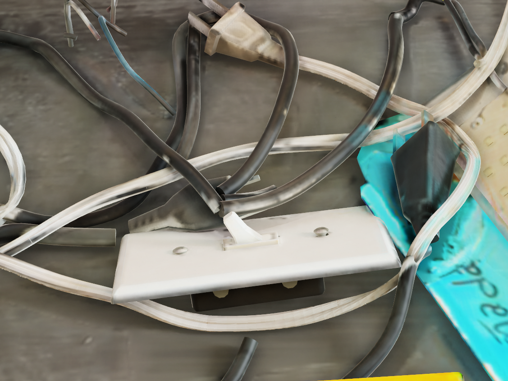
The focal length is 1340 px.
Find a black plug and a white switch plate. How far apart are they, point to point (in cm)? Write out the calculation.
Black plug: at (430, 175), depth ≈ 57.4 cm
White switch plate: at (237, 278), depth ≈ 53.8 cm
Difference in the image plane ≈ 9.2 cm
Depth difference = 57.4 - 53.8 = 3.6 cm
Distance = √(difference in the image plane² + depth difference²) = √(9.2² + 3.6²) = 9.9 cm
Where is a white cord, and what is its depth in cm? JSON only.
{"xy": [158, 312], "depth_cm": 57.1}
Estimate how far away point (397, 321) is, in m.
0.55
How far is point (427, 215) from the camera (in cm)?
56.8
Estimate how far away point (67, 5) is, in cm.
64.8
